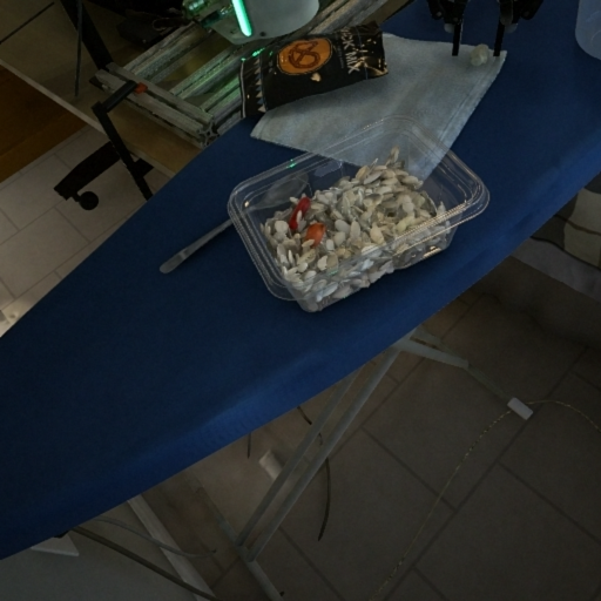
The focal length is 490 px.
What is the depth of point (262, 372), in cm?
39.8
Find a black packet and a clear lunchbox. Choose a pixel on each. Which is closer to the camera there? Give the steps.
Black packet: at (302, 63), depth ≈ 57.8 cm
Clear lunchbox: at (445, 175), depth ≈ 40.3 cm
Comparison: 40.3 < 57.8
Closer: clear lunchbox
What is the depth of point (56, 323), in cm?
46.8
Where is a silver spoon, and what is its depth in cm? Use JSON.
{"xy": [182, 254], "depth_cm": 48.0}
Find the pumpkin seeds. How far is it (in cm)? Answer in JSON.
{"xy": [353, 215], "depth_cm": 42.5}
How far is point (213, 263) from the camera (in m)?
0.473
